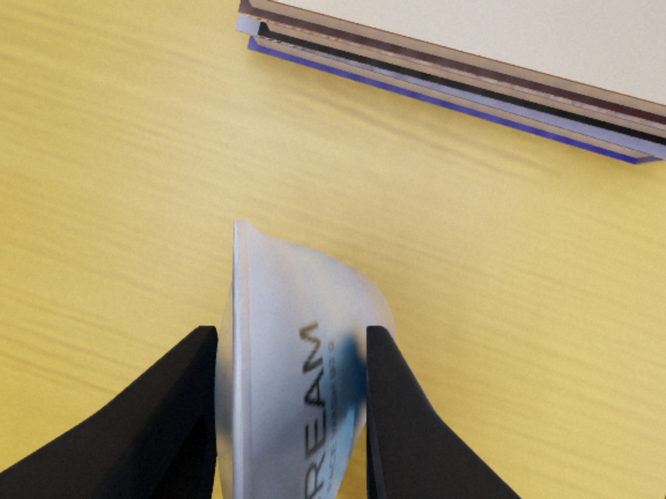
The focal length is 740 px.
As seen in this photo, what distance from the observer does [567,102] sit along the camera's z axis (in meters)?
0.236

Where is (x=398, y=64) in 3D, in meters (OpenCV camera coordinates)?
(0.023, -0.065, 0.261)

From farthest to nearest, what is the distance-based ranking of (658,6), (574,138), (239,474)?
1. (574,138)
2. (658,6)
3. (239,474)

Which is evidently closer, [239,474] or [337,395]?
[239,474]

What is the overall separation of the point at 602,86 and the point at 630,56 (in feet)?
0.037

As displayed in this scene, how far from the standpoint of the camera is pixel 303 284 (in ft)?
0.314

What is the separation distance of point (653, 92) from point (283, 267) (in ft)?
0.520

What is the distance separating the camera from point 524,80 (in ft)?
0.766

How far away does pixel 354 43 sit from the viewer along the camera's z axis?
23.6 cm

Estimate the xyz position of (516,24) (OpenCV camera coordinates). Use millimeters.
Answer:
(51, -63, 206)

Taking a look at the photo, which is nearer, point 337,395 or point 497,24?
point 337,395

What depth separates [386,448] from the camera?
8.0cm

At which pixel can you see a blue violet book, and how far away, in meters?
(620, 148), 0.286 meters

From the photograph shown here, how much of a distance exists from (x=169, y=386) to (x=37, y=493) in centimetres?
2.6

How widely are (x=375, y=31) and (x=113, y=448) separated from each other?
0.559ft

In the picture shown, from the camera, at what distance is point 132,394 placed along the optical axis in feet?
0.312

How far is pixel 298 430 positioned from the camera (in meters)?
0.091

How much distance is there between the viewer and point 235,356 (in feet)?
0.238
